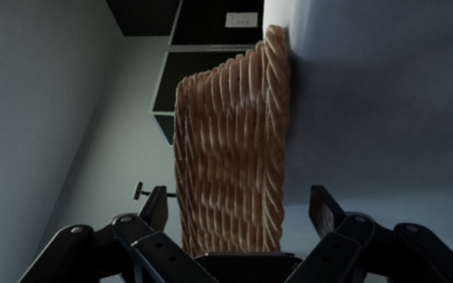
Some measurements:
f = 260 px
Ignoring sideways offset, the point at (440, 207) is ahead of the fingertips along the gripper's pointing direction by 5.0 centimetres.
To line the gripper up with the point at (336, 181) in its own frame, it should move 8.6 centimetres to the right and 1.6 centimetres down.
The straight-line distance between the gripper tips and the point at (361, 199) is 14.6 centimetres.
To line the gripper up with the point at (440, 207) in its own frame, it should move 18.1 centimetres to the right and 4.1 centimetres down.
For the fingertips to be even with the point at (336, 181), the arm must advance 4.8 centimetres.
